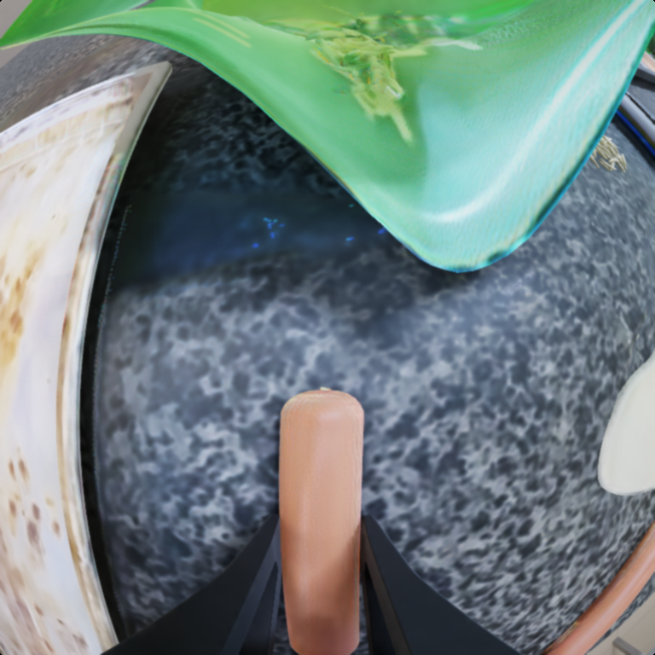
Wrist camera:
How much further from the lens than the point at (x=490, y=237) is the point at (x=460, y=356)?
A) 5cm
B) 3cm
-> A
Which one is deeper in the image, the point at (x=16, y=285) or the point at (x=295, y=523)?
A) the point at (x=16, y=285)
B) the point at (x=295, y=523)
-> A
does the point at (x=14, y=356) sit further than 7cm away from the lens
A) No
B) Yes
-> B
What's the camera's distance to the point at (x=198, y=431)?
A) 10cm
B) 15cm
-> A
